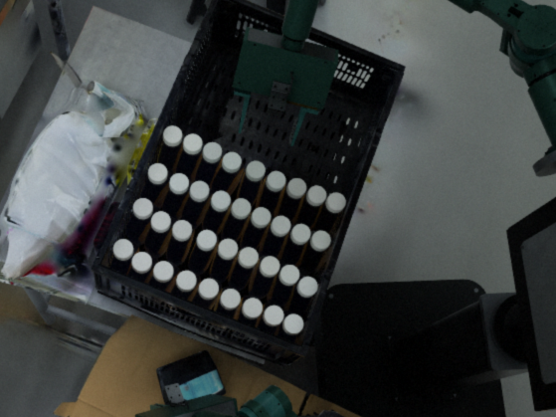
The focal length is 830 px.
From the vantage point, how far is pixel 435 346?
6.234 feet

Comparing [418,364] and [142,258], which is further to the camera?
[418,364]

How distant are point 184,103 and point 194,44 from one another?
0.178 m

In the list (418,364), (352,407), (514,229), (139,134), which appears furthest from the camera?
(352,407)

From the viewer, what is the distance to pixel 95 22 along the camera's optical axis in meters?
1.828

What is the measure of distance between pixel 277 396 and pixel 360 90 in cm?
80.2

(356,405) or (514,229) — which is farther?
(356,405)

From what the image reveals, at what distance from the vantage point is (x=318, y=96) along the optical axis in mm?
1317

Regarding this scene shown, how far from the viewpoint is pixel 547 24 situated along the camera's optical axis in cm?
132.2

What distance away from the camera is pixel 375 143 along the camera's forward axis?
5.331 feet

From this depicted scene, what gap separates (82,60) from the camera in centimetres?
179.6

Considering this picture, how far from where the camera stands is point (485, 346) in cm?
161.4

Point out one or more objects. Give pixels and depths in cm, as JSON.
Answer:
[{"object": "white plastic bag", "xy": [68, 199], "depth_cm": 158.0}]

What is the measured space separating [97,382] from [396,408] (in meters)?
0.896

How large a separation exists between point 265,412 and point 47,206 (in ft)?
2.012

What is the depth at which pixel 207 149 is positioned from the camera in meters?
1.590

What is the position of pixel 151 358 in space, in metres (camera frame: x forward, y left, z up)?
(1.615, 0.246, -0.293)

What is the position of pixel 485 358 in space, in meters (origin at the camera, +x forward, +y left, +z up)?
(1.625, -0.404, -0.292)
